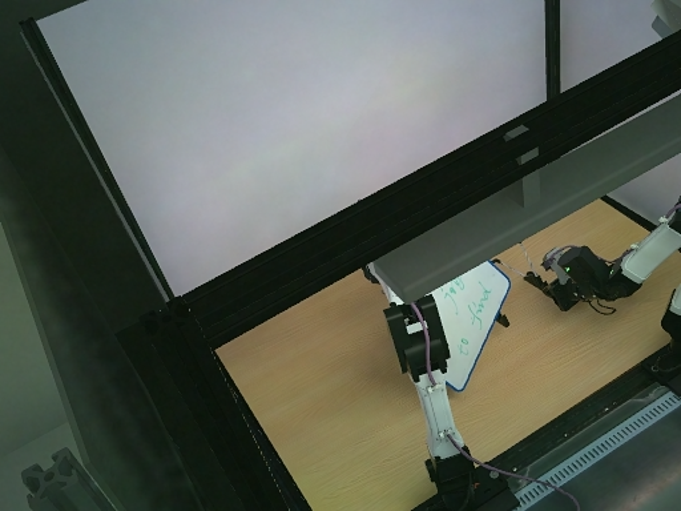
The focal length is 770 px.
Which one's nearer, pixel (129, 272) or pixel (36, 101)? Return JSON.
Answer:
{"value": "pixel (36, 101)"}
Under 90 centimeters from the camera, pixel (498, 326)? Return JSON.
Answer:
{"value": false}
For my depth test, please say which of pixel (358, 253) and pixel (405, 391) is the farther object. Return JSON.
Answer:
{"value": "pixel (405, 391)"}
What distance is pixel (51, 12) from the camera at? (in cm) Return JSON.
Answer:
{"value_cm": 251}
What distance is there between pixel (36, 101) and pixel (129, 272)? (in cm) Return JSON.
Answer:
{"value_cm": 81}
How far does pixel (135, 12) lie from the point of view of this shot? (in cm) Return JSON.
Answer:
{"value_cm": 153}
